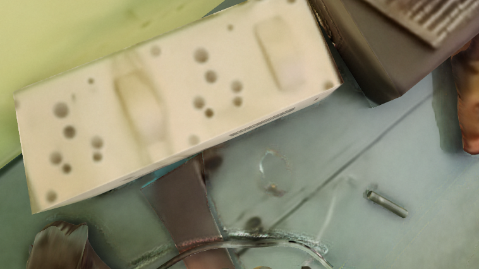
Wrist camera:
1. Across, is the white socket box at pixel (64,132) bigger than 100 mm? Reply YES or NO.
NO
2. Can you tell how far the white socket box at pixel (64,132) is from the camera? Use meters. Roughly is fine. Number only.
0.17
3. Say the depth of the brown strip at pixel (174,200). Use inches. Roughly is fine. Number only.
8
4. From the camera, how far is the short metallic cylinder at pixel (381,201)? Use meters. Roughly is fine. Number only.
0.22
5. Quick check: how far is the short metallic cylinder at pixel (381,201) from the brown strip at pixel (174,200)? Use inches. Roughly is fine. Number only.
6
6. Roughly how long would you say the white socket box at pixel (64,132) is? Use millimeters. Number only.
195
